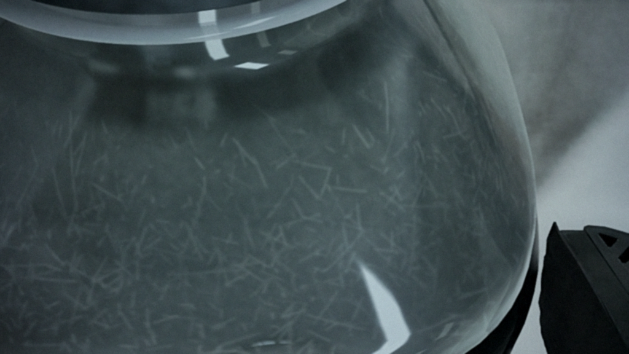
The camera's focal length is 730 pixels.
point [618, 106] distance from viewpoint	120 millimetres
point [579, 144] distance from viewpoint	128 millimetres
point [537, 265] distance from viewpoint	70 millimetres
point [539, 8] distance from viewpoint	107 millimetres
